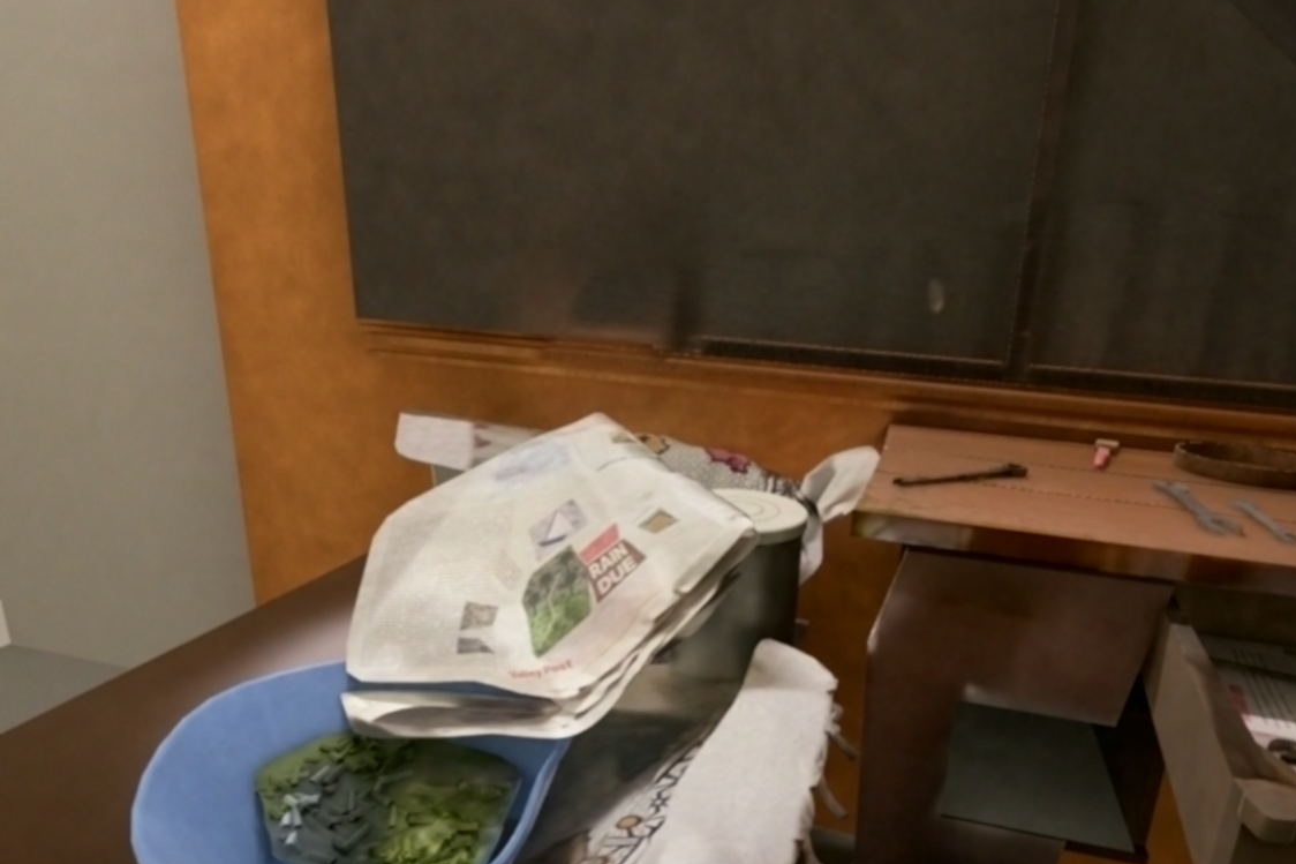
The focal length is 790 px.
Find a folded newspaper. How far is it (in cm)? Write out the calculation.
Pixel: (570, 625)
Endpoints: (365, 737), (663, 461)
Apparent size = √((663 − 365)² + (737 − 461)²) = 406 px
Actual size ≈ 44.1 cm
Depth = focal length × actual size / apparent size = 790 × 44.1 / 406 = 85.8 cm
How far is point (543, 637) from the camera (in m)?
0.817
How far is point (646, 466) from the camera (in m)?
0.982
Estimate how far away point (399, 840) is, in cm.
64.9
